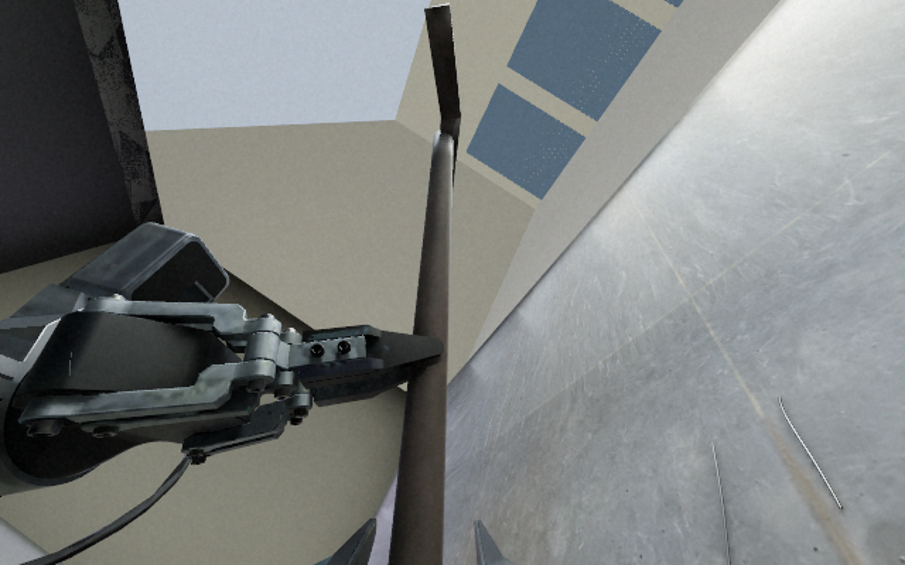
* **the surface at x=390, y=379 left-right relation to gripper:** left
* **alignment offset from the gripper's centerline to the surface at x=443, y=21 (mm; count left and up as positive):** (-5, +298)
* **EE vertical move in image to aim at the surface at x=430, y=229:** up
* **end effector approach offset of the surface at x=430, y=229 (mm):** 42
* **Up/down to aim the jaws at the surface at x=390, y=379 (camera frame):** up
